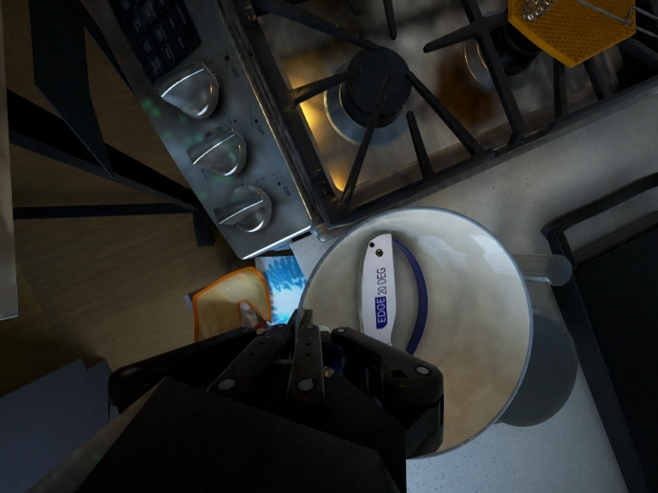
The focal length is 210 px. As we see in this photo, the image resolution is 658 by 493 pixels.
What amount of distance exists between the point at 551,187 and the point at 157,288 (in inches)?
57.71

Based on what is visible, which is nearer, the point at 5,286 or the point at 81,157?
the point at 5,286

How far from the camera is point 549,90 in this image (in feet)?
1.12

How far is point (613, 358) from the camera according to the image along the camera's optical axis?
295 millimetres

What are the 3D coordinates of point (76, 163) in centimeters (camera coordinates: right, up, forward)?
(-53.2, 17.6, 43.8)

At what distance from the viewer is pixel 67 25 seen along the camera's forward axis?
1.191ft

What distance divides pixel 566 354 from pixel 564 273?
0.13 m

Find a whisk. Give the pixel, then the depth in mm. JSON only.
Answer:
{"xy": [582, 2], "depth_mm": 231}

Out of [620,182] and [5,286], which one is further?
[620,182]

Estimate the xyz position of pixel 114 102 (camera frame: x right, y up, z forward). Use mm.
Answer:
(-1084, 729, 1049)

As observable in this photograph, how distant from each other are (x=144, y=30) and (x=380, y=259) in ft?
1.25

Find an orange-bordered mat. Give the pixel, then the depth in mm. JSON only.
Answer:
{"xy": [223, 306], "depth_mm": 871}

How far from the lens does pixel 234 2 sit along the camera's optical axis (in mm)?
212

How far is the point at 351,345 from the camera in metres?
0.10

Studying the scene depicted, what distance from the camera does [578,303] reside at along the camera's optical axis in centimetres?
27.4

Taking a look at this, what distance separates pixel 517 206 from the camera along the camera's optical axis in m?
0.30

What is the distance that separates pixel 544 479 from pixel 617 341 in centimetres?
22.6

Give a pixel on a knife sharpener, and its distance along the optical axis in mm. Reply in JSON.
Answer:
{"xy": [375, 261], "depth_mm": 191}

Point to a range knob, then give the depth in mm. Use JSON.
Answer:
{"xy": [203, 99], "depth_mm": 219}

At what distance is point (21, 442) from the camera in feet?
2.30
